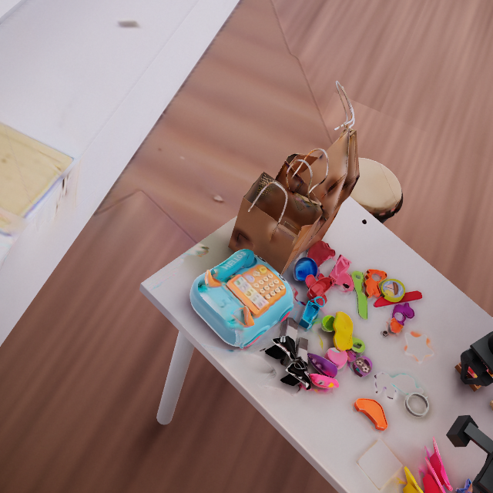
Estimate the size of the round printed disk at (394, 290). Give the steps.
Actual size ≈ 4.5 cm
Edge pixels: (382, 284), (403, 295)
Size in pixels = √((403 − 382)² + (295 − 284)²) = 24 px
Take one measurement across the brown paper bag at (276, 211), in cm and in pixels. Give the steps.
Actual size ≈ 14.3 cm
Edge pixels: (248, 190), (311, 237)
Size in pixels = √((311 − 248)² + (237 − 190)²) = 79 px
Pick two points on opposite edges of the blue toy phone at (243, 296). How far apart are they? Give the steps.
Actual size ≈ 15.3 cm
Edge pixels: (209, 326), (274, 269)
Size in pixels = √((274 − 209)² + (326 − 269)²) = 86 px
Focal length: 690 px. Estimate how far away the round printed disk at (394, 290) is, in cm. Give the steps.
Depth = focal length × actual size / size in pixels = 690 × 4.5 / 24 = 129.4 cm
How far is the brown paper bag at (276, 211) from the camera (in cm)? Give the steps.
Depth = focal length × actual size / size in pixels = 690 × 14.3 / 79 = 124.9 cm
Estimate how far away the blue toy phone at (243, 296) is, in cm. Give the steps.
Depth = focal length × actual size / size in pixels = 690 × 15.3 / 86 = 122.8 cm
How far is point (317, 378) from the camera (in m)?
1.16
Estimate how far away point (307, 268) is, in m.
1.31
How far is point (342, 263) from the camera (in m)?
1.31
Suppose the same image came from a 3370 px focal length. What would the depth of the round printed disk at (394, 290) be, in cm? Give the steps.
Depth = focal length × actual size / size in pixels = 3370 × 4.5 / 24 = 631.9 cm
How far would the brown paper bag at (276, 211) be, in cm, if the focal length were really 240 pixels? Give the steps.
Depth = focal length × actual size / size in pixels = 240 × 14.3 / 79 = 43.4 cm
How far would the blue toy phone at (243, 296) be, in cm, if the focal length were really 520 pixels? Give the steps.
Depth = focal length × actual size / size in pixels = 520 × 15.3 / 86 = 92.5 cm
